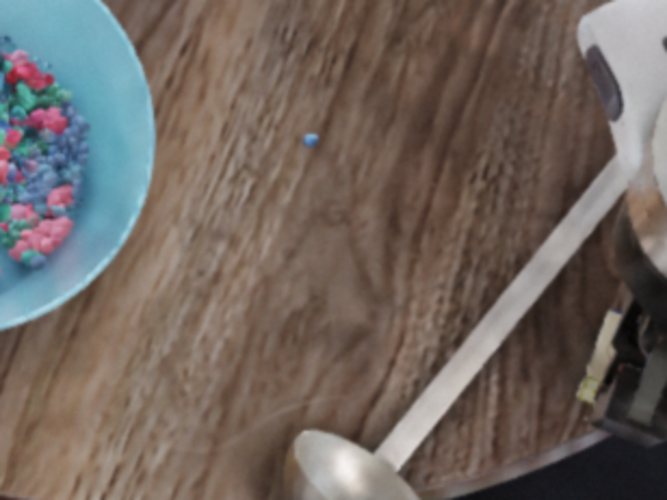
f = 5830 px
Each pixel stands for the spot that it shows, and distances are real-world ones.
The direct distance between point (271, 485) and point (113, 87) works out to 0.2 m.
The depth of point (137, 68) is 2.4 m.
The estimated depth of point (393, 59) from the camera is 2.4 m.
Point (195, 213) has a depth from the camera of 2.4 m.
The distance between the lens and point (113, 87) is 2.4 m.
